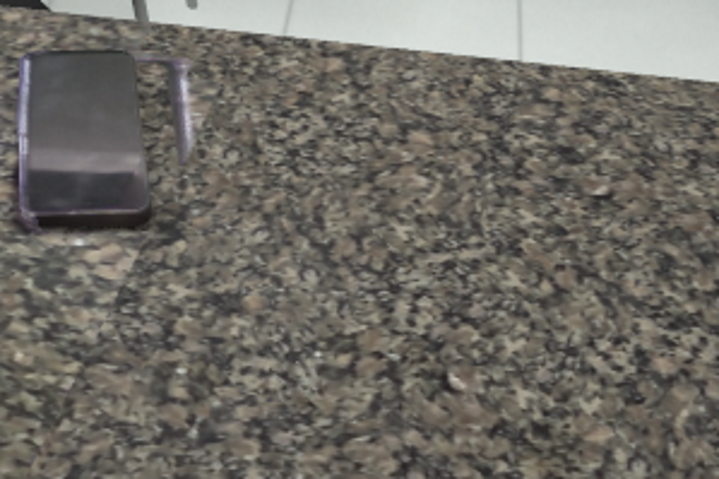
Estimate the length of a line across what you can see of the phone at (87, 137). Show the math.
Physical size ≈ 7.6 cm
Edge pixels: (19, 140), (141, 136)
Size in the image = √((141 - 19)² + (140 - 136)²) = 122 px
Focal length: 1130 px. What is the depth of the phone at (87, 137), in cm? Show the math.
Depth = focal length × physical size / size in the image = 1130 × 7.6 / 122 = 70.4 cm
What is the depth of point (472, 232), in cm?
71.2
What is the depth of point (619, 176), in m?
0.758
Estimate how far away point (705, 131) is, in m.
0.798
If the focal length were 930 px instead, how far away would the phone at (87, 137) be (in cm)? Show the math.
Depth = focal length × physical size / size in the image = 930 × 7.6 / 122 = 57.9 cm
